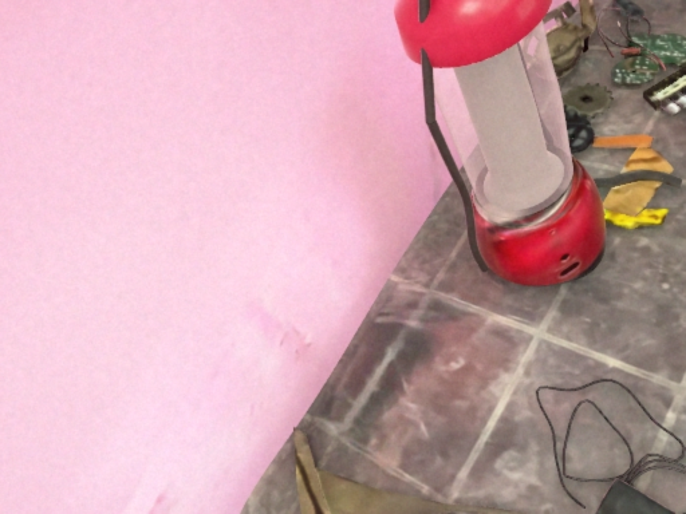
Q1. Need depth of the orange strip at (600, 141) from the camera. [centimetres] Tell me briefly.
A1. Roughly 74.2 centimeters.

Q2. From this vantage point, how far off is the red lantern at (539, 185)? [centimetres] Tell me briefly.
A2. Maybe 57.1 centimeters.

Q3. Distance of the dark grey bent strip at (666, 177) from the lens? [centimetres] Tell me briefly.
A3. Depth: 67.4 centimeters.

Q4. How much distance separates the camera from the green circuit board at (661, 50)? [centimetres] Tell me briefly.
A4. About 78.4 centimeters.

